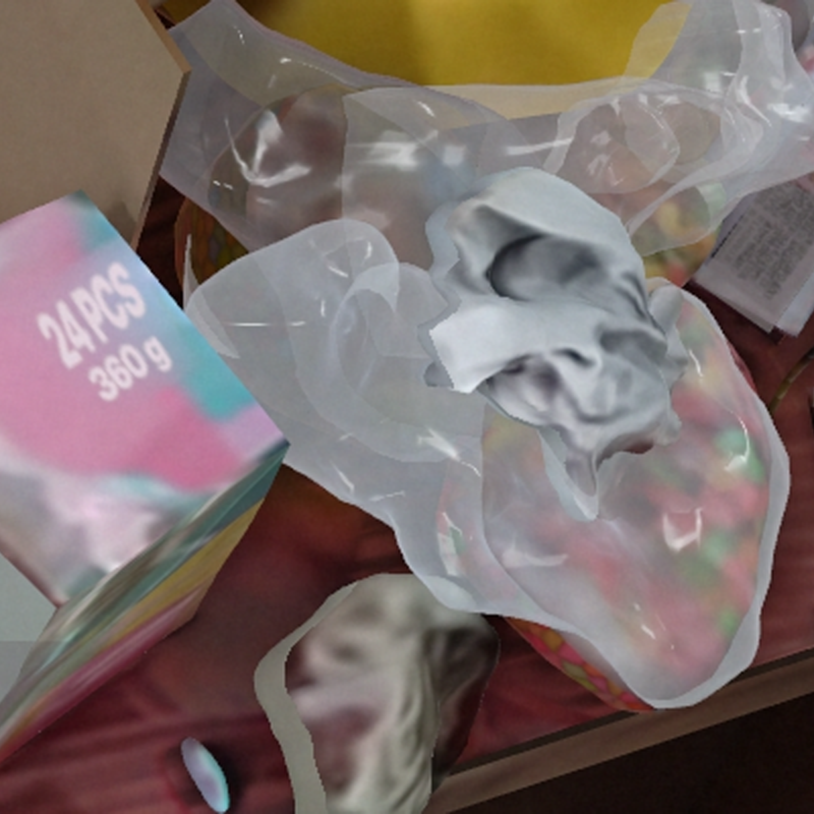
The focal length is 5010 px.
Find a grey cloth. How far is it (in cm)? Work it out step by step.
Pixel: (580, 302)
Edge pixels: (425, 233), (671, 402)
Size in pixels = sqrt((671 - 425)^2 + (402 - 233)^2) = 298 px
Physical size: about 12.5 cm
Depth = focal length * physical size / size in pixels = 5010 * 12.5 / 298 = 210.2 cm
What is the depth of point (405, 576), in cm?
203.7
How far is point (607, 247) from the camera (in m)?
2.04
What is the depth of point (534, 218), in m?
2.03
